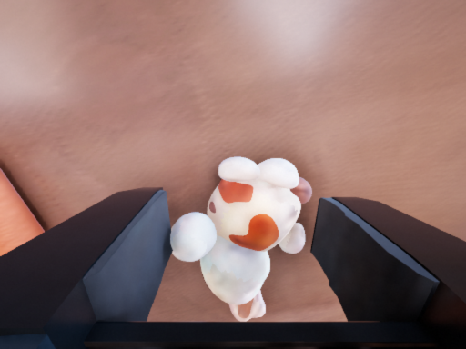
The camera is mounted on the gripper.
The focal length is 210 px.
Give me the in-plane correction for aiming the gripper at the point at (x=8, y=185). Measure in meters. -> 0.099 metres to the left; 0.003 metres up.
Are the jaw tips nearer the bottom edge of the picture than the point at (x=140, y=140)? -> Yes.
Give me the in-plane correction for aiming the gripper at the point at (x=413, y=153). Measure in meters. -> 0.074 metres to the right; 0.016 metres up.
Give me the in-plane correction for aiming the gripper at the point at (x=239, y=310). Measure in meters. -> 0.000 metres to the left; 0.062 metres down.
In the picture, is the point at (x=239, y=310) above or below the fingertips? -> Below.
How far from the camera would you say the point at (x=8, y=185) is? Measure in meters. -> 0.090 metres.
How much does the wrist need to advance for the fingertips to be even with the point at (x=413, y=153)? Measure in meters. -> 0.027 metres.
